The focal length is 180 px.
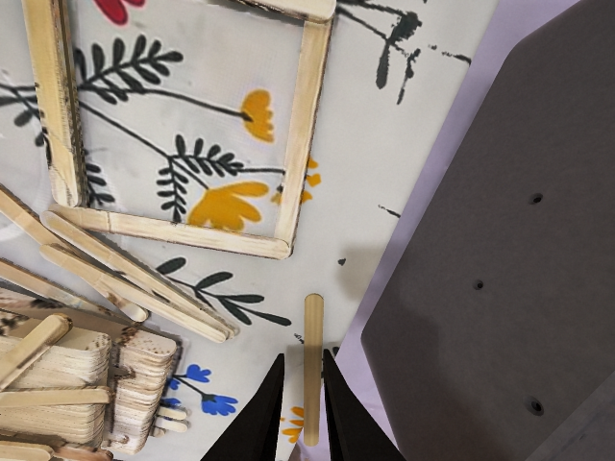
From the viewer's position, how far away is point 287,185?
0.304ft

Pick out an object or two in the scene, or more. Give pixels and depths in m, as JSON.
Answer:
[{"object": "wooden popsicle stick", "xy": [313, 309], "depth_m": 0.112}]

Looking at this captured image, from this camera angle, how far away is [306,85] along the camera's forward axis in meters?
0.082

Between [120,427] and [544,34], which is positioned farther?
[544,34]

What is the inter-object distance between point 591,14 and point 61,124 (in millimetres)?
368

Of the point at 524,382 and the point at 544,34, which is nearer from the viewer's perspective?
the point at 524,382

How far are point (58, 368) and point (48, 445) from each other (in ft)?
0.182

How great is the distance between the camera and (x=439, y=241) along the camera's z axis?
8.45 inches

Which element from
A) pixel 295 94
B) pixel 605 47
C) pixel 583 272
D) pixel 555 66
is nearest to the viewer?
pixel 295 94

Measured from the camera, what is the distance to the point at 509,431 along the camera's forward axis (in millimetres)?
114

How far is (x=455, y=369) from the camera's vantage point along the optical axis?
155mm

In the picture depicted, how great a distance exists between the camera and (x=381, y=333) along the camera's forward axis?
0.257 metres

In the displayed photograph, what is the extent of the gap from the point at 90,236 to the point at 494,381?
0.270 metres

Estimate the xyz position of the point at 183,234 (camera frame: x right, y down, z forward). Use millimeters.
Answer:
(-66, 2, 97)

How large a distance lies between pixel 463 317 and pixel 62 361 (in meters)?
0.270

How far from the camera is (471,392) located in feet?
0.457

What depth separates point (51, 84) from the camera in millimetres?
77

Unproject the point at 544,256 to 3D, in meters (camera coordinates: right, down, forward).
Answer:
(0.165, 0.018, 0.126)
